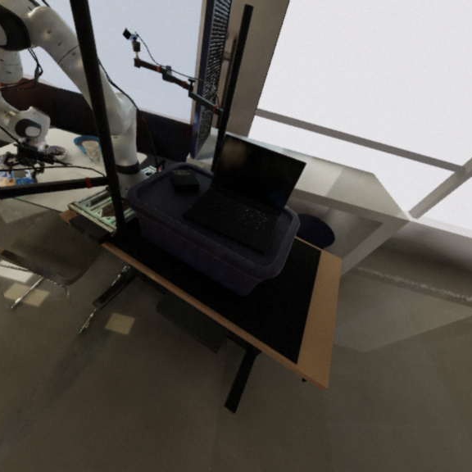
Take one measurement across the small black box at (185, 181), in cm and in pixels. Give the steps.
Physical size ~ 10.8 cm
Edge pixels: (171, 181), (198, 181)
Size in the image = 198 - 171 = 27 px
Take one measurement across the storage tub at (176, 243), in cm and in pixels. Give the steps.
Physical size ~ 49.9 cm
Edge pixels: (140, 226), (253, 288)
Size in the image = sqrt((253 - 140)**2 + (288 - 226)**2) = 129 px
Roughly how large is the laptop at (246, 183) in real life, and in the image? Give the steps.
Physical size ~ 34.8 cm
Edge pixels: (222, 236), (263, 147)
Size in the image = sqrt((263 - 222)**2 + (236 - 147)**2) = 98 px
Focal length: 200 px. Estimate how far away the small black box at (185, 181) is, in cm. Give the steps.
Depth = focal length * physical size / size in the image = 200 * 10.8 / 27 = 80.0 cm
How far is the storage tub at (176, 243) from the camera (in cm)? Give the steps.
Depth = focal length * physical size / size in the image = 200 * 49.9 / 129 = 77.4 cm
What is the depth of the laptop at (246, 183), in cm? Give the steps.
Depth = focal length * physical size / size in the image = 200 * 34.8 / 98 = 71.0 cm
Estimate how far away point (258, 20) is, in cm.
140.7
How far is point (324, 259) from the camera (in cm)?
97.6
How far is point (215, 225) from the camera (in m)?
0.672
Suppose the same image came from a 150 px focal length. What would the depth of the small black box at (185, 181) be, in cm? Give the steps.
Depth = focal length * physical size / size in the image = 150 * 10.8 / 27 = 60.0 cm
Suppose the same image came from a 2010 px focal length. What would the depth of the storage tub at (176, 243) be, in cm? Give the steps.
Depth = focal length * physical size / size in the image = 2010 * 49.9 / 129 = 777.5 cm
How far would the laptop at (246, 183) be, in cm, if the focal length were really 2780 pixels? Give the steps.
Depth = focal length * physical size / size in the image = 2780 * 34.8 / 98 = 987.2 cm
